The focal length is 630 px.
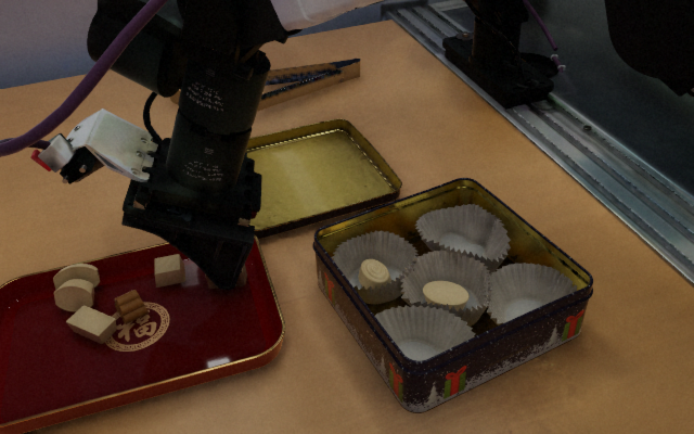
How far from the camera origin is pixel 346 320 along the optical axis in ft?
1.711

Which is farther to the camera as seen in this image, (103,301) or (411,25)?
(411,25)

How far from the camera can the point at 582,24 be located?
1020mm

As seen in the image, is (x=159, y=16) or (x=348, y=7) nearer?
(x=348, y=7)

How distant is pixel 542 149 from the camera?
73.5 cm

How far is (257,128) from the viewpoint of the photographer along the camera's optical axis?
0.803 m

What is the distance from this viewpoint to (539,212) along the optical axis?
63.8 centimetres

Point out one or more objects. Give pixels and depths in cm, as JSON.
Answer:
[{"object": "white chocolate cube", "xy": [172, 273], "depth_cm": 56.8}, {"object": "white paper cup", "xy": [447, 227], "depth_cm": 60.7}]

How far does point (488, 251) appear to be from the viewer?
576 millimetres

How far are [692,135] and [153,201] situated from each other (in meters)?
0.618

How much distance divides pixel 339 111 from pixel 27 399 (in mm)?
505

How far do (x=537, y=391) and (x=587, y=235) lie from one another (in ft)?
0.651

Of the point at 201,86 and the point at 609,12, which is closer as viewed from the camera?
the point at 609,12

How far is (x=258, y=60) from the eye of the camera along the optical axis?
17.53 inches

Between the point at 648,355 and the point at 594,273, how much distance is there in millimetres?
94

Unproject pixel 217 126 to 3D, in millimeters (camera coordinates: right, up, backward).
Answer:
(-92, 64, -445)

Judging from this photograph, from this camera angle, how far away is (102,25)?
0.431m

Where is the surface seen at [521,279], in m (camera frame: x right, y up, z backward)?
(0.148, -0.053, -0.534)
